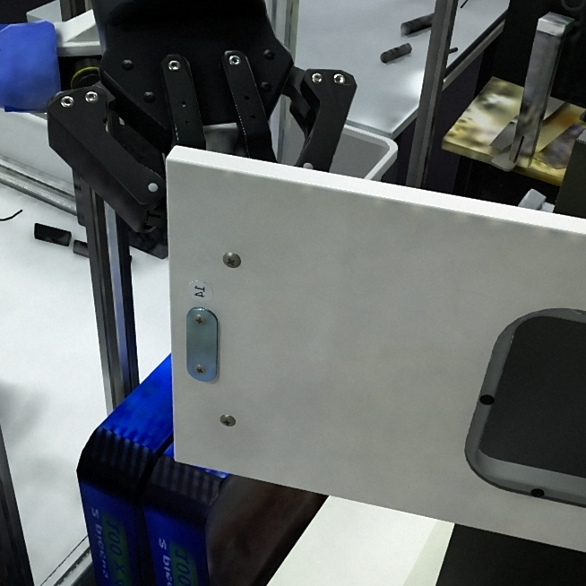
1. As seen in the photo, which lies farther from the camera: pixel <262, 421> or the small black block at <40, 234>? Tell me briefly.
The small black block at <40, 234>, I'd say.
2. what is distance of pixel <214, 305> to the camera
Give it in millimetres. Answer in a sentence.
The camera is 299 mm from pixel <214, 305>.
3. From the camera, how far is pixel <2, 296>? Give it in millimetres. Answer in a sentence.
I'd say 1738 mm.
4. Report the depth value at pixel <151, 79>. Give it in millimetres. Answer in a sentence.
It's about 344 mm away.
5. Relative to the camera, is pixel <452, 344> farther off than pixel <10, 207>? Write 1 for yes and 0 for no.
0
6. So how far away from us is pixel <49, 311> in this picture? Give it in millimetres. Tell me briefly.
1712 mm, roughly.
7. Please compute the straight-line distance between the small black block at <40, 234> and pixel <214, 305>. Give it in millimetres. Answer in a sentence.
That's roughly 1670 mm.
